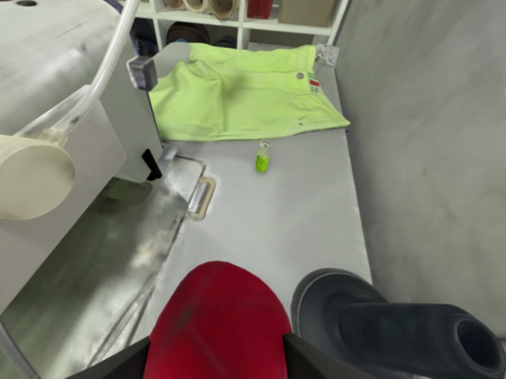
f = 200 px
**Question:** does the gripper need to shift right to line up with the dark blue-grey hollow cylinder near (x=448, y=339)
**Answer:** Yes

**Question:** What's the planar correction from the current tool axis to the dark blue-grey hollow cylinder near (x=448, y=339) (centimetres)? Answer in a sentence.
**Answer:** The gripper should go 13.1 centimeters right and 2.6 centimeters down.

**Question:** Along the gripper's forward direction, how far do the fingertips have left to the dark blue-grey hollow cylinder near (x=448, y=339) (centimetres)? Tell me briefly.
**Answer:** Something like 4.0 centimeters.

